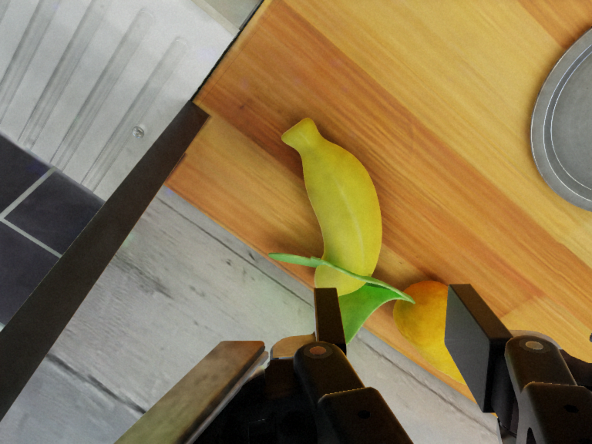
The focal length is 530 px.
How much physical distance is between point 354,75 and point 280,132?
0.142 ft

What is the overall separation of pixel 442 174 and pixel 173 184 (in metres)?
0.134

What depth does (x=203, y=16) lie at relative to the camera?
229 mm

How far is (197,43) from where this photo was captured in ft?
0.771

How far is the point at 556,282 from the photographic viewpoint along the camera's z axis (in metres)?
0.280

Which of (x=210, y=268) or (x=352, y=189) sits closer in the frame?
(x=352, y=189)

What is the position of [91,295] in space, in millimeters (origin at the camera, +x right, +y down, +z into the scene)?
(-79, 28, 206)

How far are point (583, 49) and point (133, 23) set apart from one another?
0.617 feet

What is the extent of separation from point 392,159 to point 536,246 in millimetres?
88

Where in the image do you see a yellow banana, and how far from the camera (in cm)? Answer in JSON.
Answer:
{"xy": [331, 166], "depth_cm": 23.2}

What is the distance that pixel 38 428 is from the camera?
163 millimetres

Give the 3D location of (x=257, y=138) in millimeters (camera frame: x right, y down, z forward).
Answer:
(-18, -40, 256)

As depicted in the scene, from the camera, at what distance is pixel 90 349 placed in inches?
7.52

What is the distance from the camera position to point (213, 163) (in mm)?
266

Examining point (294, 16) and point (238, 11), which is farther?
point (238, 11)

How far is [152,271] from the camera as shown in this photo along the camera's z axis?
23.4 centimetres

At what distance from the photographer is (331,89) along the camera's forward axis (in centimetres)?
23.9
